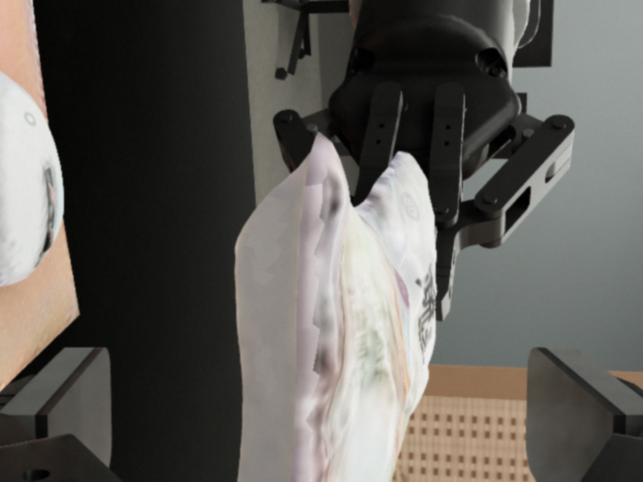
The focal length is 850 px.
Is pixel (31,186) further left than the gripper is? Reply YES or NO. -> YES
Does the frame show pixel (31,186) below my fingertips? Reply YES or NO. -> NO
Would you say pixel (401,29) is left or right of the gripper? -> right
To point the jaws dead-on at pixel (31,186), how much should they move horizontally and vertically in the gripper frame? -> 4.5 inches to the left, 0.9 inches up
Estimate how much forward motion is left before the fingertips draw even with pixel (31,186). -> 8.7 inches
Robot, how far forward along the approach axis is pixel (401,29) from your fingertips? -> 9.1 inches
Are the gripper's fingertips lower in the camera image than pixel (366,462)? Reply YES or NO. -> NO
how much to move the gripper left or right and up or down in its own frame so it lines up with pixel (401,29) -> 1.8 inches to the right, 3.5 inches up
